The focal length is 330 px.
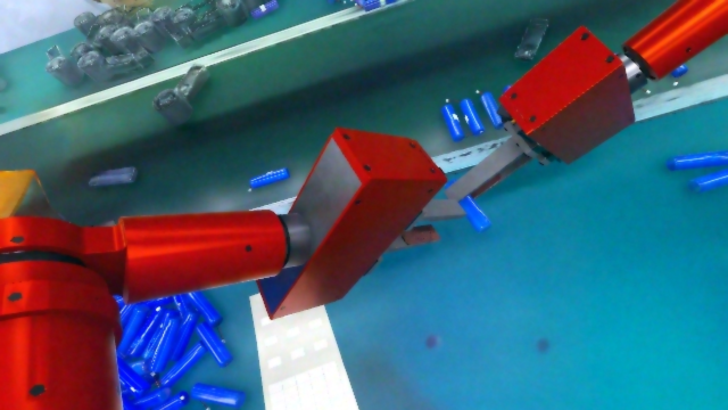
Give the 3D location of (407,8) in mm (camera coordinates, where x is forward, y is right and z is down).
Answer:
(702, 93, -417)

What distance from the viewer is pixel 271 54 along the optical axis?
0.730m

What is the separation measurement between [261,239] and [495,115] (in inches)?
18.18

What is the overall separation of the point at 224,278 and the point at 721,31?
1.268 ft

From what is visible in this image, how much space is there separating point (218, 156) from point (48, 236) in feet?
1.755

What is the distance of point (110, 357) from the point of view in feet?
0.401

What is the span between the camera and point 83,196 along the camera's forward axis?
0.663m

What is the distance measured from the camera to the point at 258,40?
0.750m

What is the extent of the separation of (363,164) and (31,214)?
61.5 centimetres

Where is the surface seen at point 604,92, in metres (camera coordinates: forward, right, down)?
(0.251, 0.183, -0.085)

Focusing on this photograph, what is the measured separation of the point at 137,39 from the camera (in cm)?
77.6

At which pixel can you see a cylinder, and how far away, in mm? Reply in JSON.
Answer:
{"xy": [216, 347], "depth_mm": 432}

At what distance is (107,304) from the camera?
13.0 centimetres

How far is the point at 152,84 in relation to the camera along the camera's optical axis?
76.3 centimetres

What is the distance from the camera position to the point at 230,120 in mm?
670

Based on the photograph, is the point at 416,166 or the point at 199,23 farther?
the point at 199,23

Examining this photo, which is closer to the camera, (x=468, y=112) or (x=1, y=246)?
(x=1, y=246)

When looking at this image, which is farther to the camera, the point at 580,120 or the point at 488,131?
the point at 488,131
